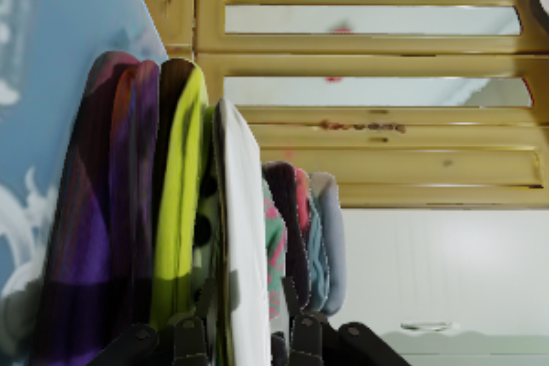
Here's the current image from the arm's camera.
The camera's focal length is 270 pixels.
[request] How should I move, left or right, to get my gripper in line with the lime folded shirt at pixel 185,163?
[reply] left
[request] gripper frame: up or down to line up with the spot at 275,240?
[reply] down
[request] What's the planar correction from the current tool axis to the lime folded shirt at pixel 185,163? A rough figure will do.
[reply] 4 cm left; 8 cm up
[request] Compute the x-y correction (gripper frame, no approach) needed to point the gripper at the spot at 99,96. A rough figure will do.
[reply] 10 cm left; 12 cm up
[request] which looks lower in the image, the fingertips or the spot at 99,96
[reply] the fingertips
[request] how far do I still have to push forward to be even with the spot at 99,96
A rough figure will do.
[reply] about 4 cm
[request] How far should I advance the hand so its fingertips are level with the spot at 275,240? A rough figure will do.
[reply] about 37 cm
